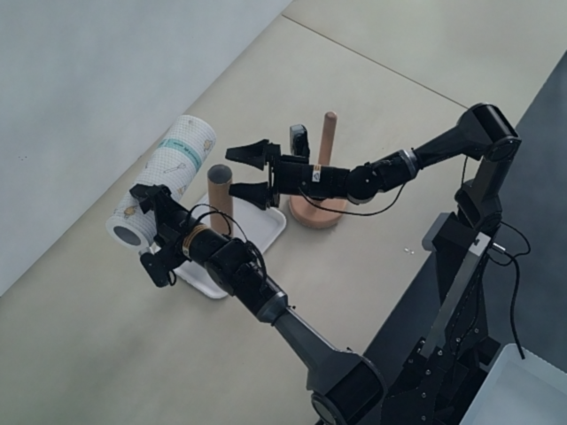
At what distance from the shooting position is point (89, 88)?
5.290ft

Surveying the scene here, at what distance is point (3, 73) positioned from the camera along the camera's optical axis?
4.503 ft

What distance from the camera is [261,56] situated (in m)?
2.123

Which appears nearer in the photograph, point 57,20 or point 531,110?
point 57,20

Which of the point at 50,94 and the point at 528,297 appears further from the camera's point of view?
the point at 528,297

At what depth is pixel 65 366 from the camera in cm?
166.0

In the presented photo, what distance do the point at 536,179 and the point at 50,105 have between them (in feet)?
6.165

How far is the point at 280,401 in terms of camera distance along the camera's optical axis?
163.9 centimetres

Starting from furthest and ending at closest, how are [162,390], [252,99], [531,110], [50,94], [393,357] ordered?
[531,110]
[393,357]
[252,99]
[162,390]
[50,94]

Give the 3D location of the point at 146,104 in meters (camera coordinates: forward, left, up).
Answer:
(1.837, 0.304, 0.239)

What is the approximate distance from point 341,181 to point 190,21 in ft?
2.052

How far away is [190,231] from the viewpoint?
125.5 centimetres

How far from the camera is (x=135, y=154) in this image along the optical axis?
1.915 meters

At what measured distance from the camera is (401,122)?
202.6 centimetres

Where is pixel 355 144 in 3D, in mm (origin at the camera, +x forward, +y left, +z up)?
(1984, -173, 163)

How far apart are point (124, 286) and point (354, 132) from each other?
0.668 meters

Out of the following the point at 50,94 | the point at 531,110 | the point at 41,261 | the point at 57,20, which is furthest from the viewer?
the point at 531,110

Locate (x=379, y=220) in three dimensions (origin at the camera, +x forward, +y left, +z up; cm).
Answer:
(187.3, -21.8, -1.9)

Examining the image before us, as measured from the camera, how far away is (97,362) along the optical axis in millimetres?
1666

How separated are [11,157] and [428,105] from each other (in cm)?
103.2

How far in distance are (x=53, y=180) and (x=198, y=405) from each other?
1.766 feet

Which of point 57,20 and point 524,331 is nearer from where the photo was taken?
point 57,20

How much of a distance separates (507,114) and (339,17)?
1.694 feet
